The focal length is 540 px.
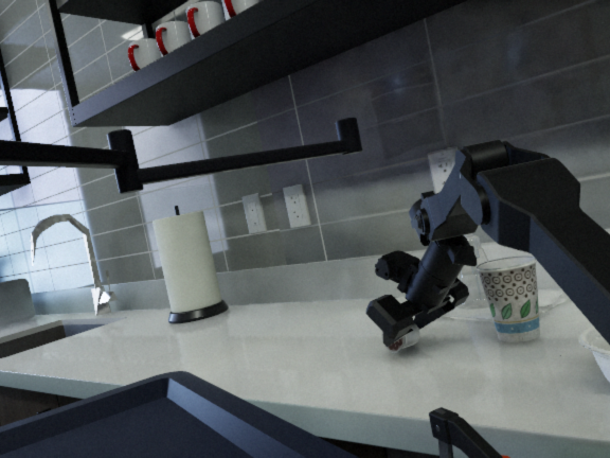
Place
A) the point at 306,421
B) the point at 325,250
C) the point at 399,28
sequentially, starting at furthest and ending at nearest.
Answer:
the point at 325,250
the point at 399,28
the point at 306,421

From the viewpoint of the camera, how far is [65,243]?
234.4 centimetres

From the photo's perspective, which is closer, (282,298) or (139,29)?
(282,298)

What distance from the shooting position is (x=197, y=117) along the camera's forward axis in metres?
1.669

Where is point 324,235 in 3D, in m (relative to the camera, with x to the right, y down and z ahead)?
(0.052, 0.018, 1.420)

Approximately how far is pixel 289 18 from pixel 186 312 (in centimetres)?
88.7

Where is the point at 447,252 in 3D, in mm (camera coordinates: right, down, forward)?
(195, 33, 729)

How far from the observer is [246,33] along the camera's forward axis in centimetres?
104.9

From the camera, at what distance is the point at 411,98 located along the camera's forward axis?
119.7cm

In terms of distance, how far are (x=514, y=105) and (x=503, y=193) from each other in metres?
0.713

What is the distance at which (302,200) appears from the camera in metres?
1.440

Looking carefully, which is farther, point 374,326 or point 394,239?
point 394,239

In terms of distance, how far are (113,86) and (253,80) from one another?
0.350 m

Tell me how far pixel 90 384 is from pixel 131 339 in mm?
359

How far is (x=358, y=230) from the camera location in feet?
4.424

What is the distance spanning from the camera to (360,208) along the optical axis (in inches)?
52.49

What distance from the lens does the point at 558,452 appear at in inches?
19.88

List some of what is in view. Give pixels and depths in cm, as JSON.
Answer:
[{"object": "paper cup", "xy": [504, 295], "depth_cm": 77.3}, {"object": "paper roll", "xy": [178, 254], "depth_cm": 153.5}]
